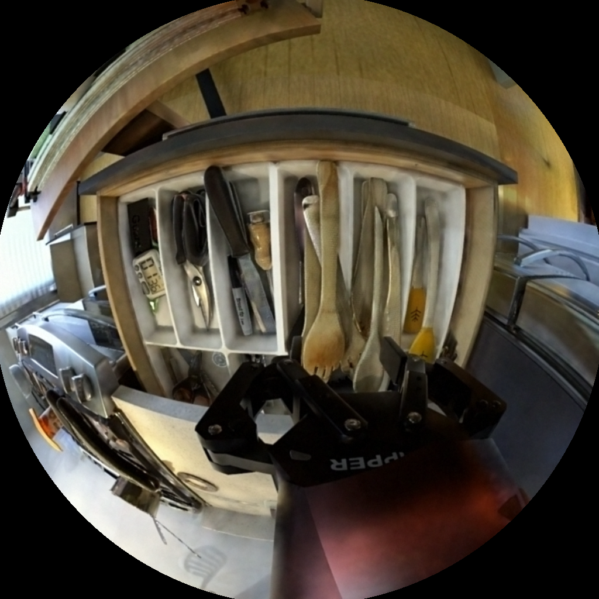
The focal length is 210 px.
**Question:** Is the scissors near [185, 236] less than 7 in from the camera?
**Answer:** No

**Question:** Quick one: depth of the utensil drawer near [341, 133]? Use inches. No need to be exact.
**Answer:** That's 6 in.

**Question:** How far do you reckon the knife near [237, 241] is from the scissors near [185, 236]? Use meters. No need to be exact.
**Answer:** roughly 0.09 m

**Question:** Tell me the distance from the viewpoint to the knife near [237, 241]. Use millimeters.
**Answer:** 269 mm or so.

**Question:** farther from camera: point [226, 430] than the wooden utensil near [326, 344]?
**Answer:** No

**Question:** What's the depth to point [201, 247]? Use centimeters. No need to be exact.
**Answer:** Roughly 30 cm.

